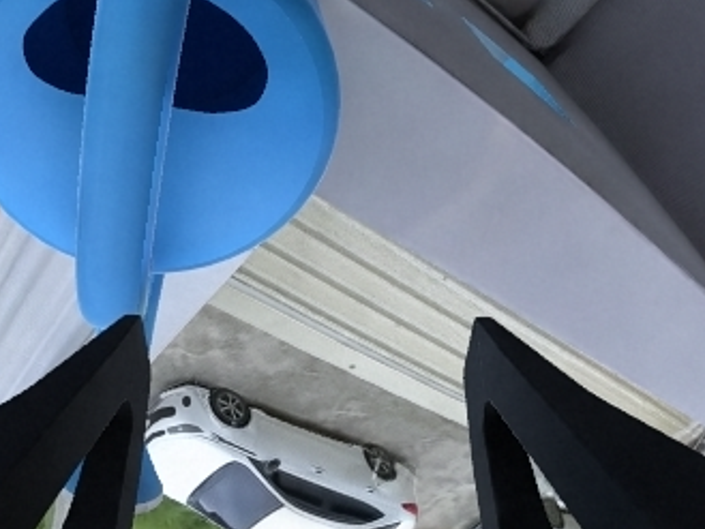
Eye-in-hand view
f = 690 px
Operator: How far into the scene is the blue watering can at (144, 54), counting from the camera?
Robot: Around 5.6 inches
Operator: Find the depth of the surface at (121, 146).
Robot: Around 6.1 inches
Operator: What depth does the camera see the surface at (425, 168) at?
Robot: Around 15.3 inches
